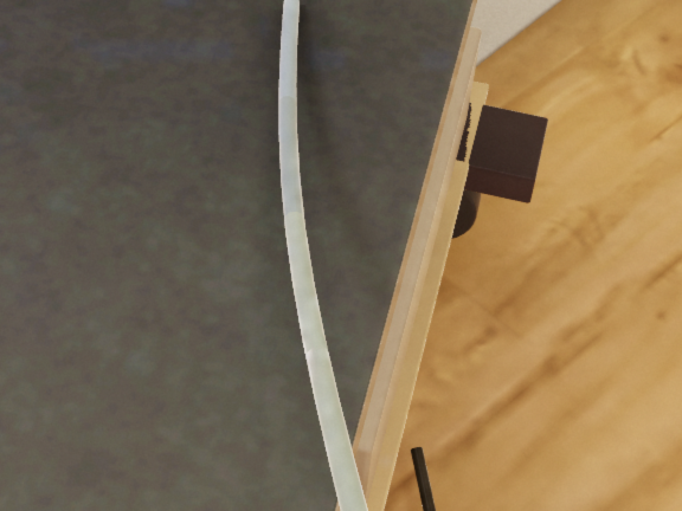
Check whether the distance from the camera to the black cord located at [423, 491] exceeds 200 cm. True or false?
false
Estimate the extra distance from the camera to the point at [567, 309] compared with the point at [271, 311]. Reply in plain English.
My estimate is 91.6 cm.
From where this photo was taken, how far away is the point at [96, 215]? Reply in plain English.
31.7 cm.
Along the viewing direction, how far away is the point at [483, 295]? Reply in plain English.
It's 122.5 cm away.
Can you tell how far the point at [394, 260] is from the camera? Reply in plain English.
The depth is 31.5 cm.
